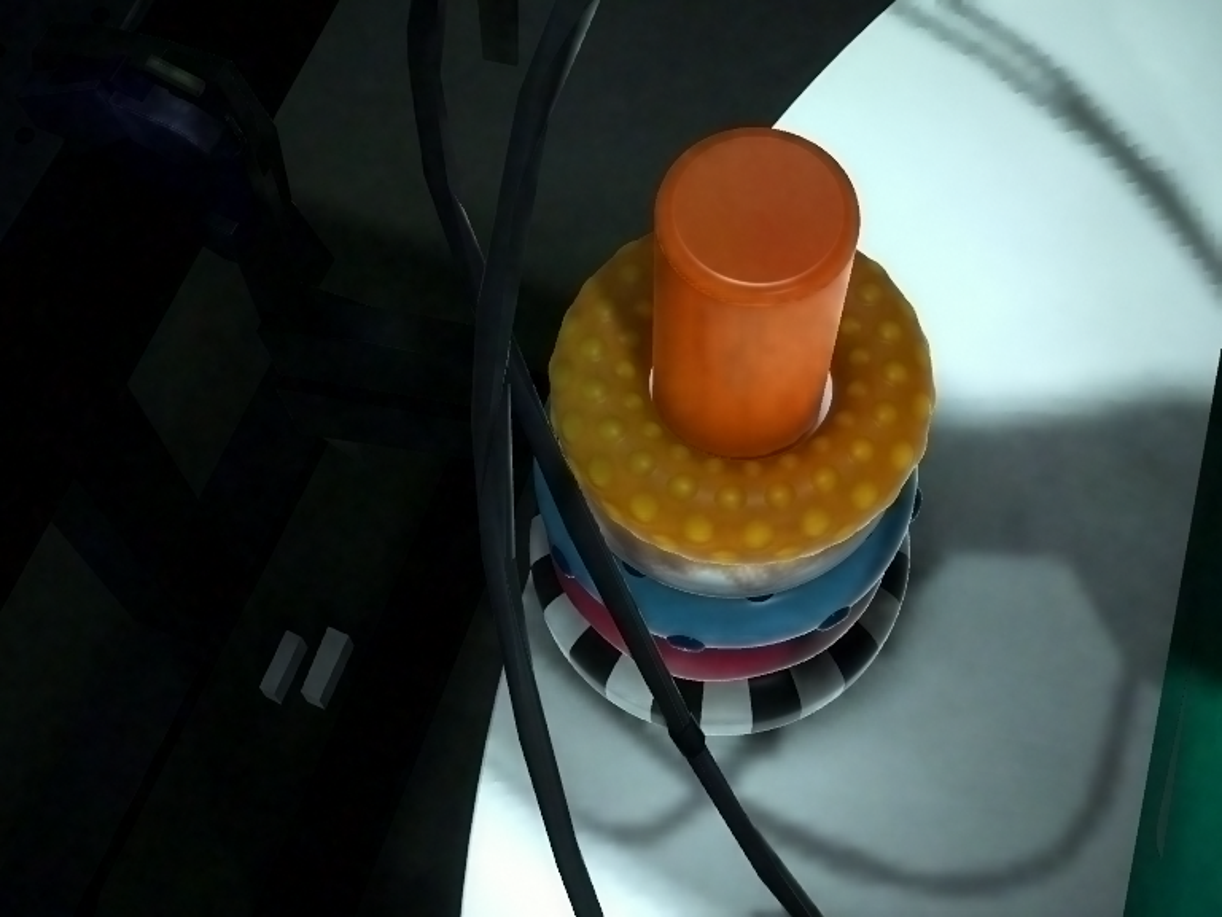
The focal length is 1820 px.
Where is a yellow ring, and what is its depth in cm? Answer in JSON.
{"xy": [595, 376], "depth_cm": 40.4}
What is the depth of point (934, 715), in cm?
49.6
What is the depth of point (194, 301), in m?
1.71
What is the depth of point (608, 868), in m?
0.48
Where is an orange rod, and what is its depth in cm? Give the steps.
Pixel: (745, 266)
Opposite edges: (654, 292), (846, 295)
Size in the image = √((846 − 654)² + (295 − 292)²) = 192 px
Physical size ≈ 3.8 cm
Distance = focal length × physical size ÷ size in the image = 1820 × 3.8 ÷ 192 = 36.0 cm
